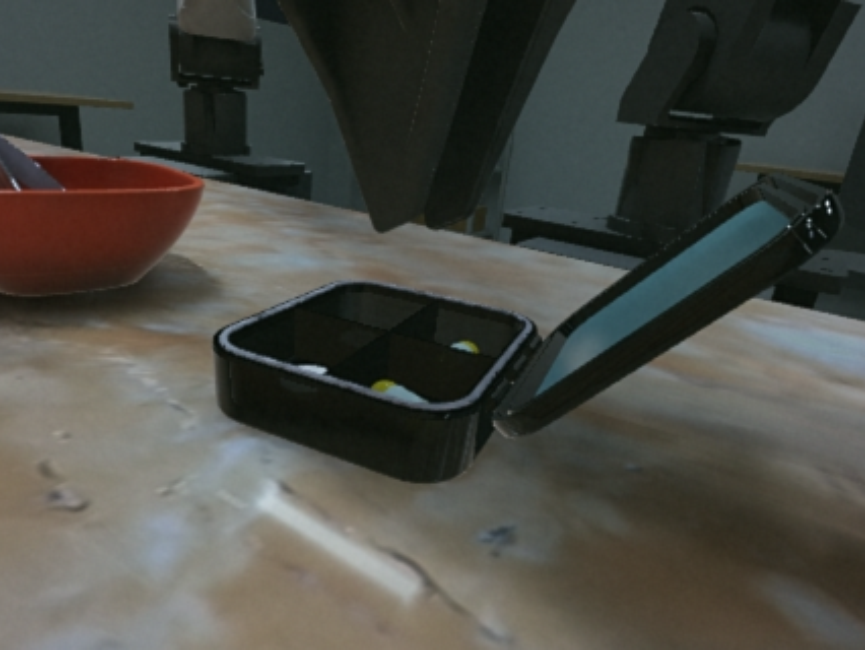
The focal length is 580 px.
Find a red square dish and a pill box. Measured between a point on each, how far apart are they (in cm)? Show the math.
Red square dish: pixel (86, 234), depth: about 17.8 cm
Pill box: pixel (301, 401), depth: about 11.9 cm
Difference in the image plane: about 8.8 cm
Depth difference = 17.8 - 11.9 = 5.9 cm
Distance = sqrt(difference in the image plane^2 + depth difference^2) = sqrt(8.8^2 + 5.9^2) = 10.6 cm
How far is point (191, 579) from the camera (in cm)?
8.8
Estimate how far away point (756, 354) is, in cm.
20.6
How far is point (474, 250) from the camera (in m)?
0.323
